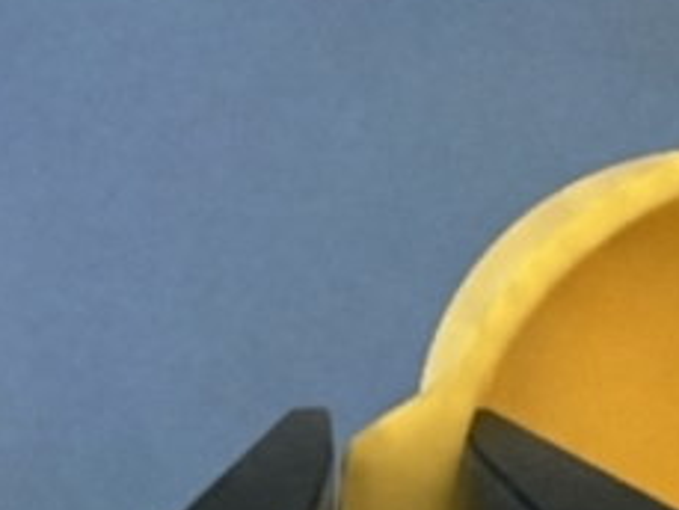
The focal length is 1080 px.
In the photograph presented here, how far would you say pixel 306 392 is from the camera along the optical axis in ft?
0.81

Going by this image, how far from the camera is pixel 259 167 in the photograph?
0.24 m

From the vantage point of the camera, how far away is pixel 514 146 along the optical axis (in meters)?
0.24

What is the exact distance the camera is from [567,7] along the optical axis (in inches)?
9.28

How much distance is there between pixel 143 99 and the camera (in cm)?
23.6

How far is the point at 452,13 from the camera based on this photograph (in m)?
0.23

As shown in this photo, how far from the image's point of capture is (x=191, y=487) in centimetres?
25.0

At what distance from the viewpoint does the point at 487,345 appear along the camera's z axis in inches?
3.80

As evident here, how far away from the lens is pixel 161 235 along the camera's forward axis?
0.24 meters
